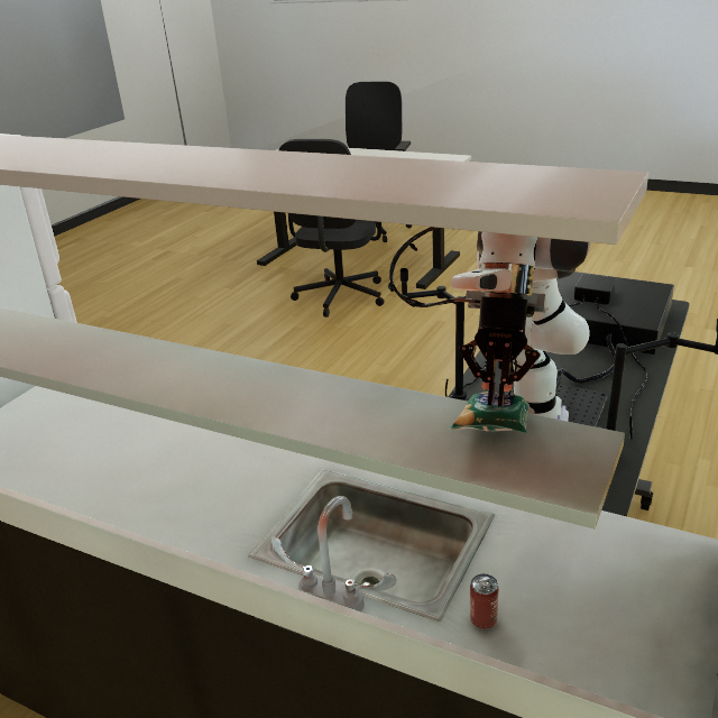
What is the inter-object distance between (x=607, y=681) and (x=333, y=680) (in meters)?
0.549

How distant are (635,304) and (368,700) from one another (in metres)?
1.638

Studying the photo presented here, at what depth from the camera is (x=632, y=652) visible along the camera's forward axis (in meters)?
1.496

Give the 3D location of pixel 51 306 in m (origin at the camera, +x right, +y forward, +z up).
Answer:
(-1.041, 2.600, 0.176)

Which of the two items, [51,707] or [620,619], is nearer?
[620,619]

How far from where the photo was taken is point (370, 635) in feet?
4.869

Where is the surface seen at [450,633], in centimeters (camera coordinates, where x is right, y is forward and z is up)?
(18.6, 156.4, -55.8)

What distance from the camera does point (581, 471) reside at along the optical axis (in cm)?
118.7

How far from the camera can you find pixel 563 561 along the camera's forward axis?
1.720 meters

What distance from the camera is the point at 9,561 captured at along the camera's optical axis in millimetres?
2056

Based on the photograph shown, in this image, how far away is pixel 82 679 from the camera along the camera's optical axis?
2.187 meters

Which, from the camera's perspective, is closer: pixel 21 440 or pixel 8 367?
pixel 8 367

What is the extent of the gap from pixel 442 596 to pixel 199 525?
0.636 meters

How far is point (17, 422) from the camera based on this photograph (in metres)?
2.385

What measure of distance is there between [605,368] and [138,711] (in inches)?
67.43

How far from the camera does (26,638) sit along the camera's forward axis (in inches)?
88.09

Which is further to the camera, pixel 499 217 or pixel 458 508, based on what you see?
pixel 458 508
